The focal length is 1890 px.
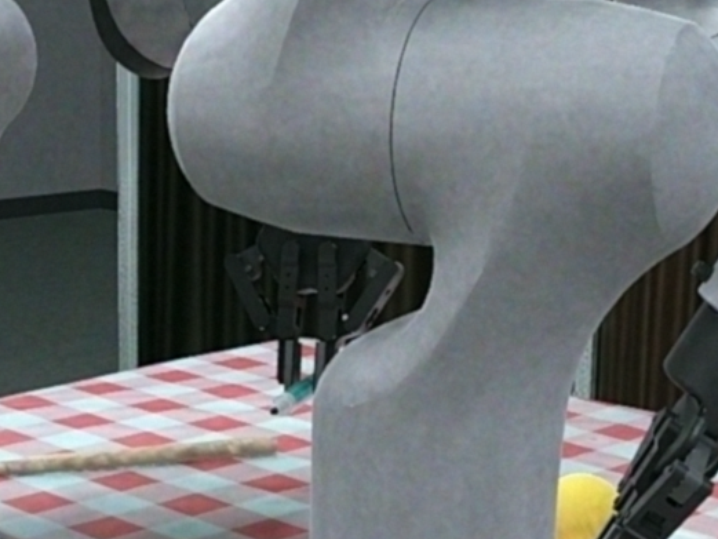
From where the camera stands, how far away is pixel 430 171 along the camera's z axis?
764 mm

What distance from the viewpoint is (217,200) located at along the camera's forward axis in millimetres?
840

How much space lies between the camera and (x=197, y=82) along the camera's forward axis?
81.3cm

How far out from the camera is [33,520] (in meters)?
1.356

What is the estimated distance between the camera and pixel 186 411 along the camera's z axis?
1664 millimetres

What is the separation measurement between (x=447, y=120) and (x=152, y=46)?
0.602 meters

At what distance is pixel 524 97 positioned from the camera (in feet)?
2.437

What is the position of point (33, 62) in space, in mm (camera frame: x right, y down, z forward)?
(-193, -123, 1121)

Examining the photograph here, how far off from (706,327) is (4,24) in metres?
0.439

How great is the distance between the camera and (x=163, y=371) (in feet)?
5.940

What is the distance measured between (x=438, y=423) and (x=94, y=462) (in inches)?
29.13

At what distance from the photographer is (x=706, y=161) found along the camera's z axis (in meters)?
0.743

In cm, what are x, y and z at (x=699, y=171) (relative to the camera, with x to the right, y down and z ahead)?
(13.4, -3.9, 74.2)
